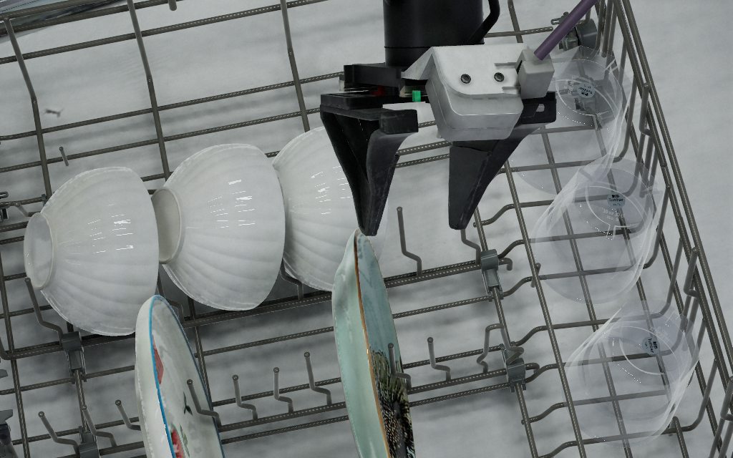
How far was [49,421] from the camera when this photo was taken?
1722 mm

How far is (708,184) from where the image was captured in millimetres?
1784

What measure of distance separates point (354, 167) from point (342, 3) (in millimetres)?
473

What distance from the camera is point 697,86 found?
1.817 m

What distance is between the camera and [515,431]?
5.613 feet

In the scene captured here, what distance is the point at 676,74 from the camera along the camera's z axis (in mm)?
1821

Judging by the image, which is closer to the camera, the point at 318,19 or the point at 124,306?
the point at 124,306

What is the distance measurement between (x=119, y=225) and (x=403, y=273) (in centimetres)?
23.9

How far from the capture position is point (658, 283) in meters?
1.754

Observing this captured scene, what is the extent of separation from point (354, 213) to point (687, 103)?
31.5 cm

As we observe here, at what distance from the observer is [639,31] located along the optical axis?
1.837 m

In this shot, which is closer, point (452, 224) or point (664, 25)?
point (452, 224)

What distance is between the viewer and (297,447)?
1710 millimetres

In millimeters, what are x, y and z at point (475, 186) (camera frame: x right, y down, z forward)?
(64, -25, 1392)

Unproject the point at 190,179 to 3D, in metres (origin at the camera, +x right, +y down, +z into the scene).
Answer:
(-0.122, -0.034, 1.654)

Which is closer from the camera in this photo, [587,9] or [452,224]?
[587,9]

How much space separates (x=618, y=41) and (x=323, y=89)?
23.1 cm
